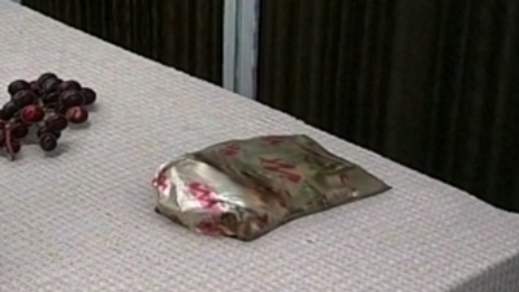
<question>What's the distance from my viewpoint to the foil packet at (246, 180)?</question>
<answer>118.6 cm</answer>
<question>Give an estimate of the overall length of the foil packet at (246, 180).</question>
<answer>17.2 cm</answer>
